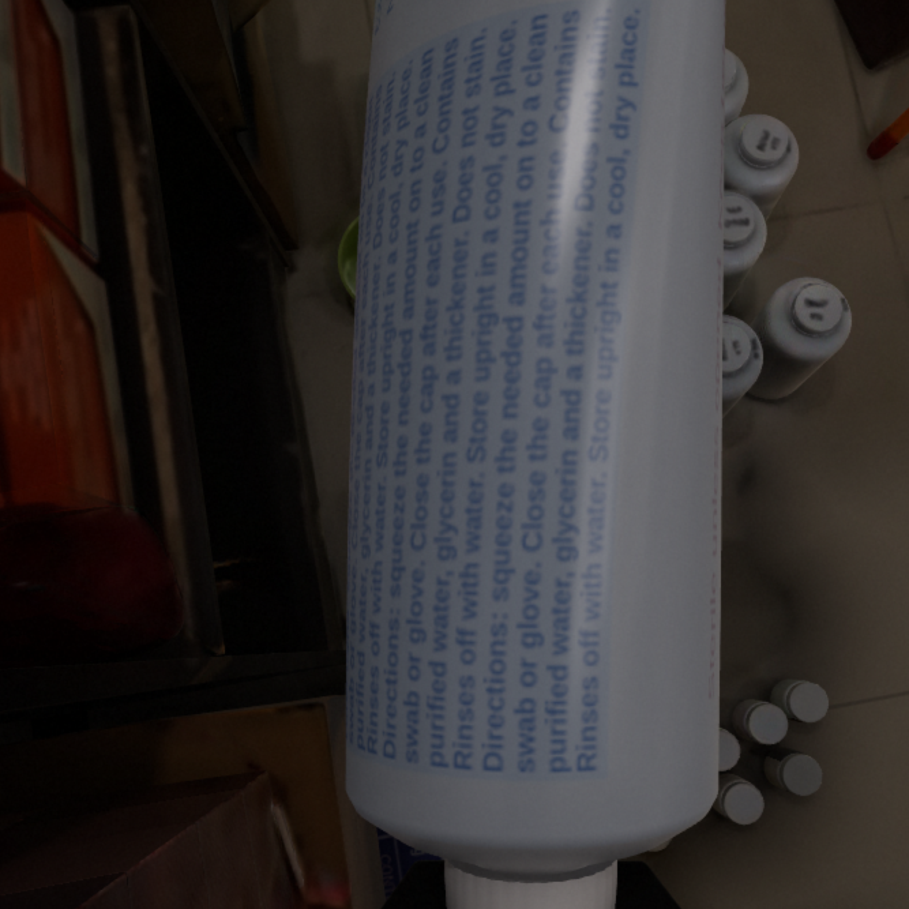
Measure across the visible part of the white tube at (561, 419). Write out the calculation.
True size ~ 3.5 cm
Opposite edges: (350, 418), (722, 421)
Size in pixels = sqrt((722 - 350)**2 + (421 - 418)**2) = 372 px
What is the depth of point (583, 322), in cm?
8.4
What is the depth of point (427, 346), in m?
0.09
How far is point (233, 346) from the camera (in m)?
1.11
